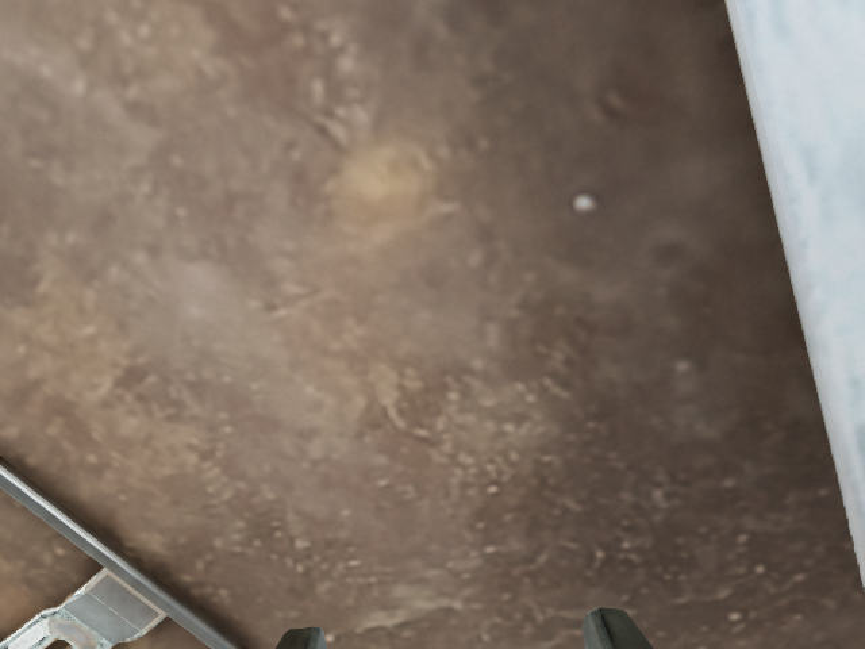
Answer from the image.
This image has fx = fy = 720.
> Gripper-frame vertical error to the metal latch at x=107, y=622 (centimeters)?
down: 13.3
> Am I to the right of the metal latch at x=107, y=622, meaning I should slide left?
Yep
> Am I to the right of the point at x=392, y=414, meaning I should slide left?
Yep
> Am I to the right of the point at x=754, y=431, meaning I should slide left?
Nope
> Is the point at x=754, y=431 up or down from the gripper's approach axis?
down
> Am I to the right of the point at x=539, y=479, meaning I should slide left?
Nope
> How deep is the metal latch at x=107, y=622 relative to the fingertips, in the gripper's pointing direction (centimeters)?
11.2
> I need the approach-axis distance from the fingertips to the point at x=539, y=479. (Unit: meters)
0.105
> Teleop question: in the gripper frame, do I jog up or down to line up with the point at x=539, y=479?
down
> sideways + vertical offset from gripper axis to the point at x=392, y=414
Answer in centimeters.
left: 1.3, then down: 4.2
